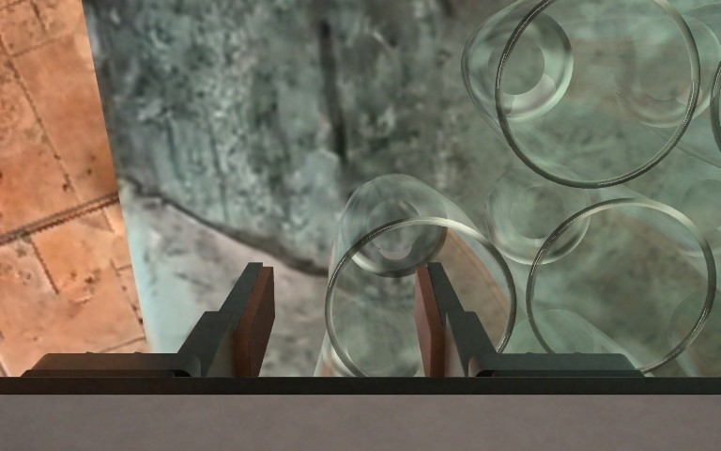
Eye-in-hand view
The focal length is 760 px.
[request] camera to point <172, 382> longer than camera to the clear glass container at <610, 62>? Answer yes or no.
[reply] No.
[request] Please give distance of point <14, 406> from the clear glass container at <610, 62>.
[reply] 0.246 meters.
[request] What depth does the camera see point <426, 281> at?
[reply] 0.191 meters.
